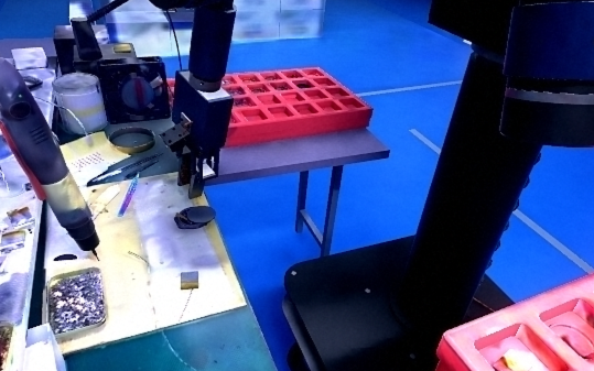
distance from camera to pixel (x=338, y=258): 1150 millimeters
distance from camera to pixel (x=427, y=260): 876 millimeters
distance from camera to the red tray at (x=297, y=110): 1223 millimeters
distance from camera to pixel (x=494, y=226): 784 millimeters
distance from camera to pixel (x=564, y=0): 265 millimeters
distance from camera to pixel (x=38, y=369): 391 millimeters
